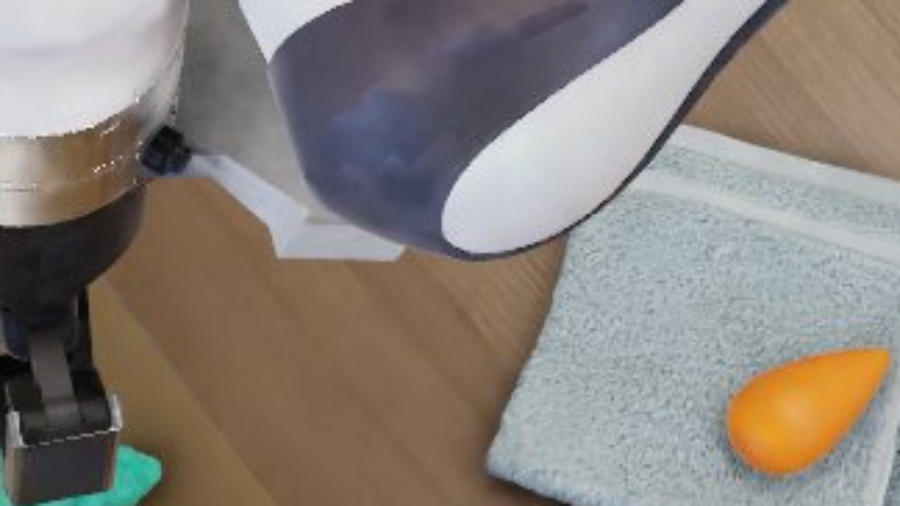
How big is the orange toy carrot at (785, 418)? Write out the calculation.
Physical size ≈ 6.3 cm
Endpoints: (744, 459), (854, 350)
Size in pixels = √((854 − 744)² + (459 − 350)²) = 155 px
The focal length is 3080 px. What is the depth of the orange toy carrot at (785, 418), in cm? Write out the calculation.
Distance = focal length × physical size ÷ size in pixels = 3080 × 6.3 ÷ 155 = 125.2 cm
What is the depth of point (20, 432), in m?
0.887
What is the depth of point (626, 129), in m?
0.759
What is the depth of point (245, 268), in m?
1.279
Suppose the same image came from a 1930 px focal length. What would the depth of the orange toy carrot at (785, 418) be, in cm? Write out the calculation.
Distance = focal length × physical size ÷ size in pixels = 1930 × 6.3 ÷ 155 = 78.4 cm
